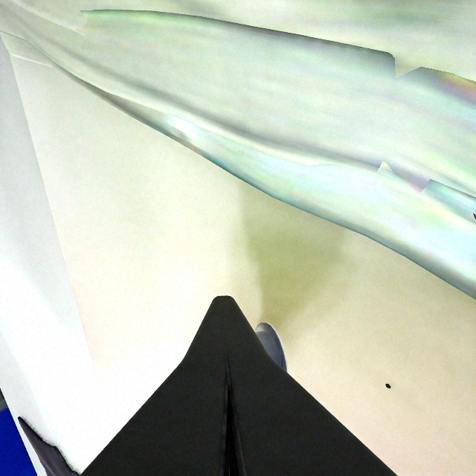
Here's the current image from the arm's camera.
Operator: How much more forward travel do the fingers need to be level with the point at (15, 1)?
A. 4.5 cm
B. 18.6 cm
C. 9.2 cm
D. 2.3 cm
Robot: A
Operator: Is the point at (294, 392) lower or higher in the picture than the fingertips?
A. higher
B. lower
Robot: B
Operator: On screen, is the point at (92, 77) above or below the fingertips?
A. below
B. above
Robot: B
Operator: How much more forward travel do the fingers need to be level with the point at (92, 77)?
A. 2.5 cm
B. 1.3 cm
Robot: A
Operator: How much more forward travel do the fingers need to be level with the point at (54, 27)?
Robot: 3.1 cm
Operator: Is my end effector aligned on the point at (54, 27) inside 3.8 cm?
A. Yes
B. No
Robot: B
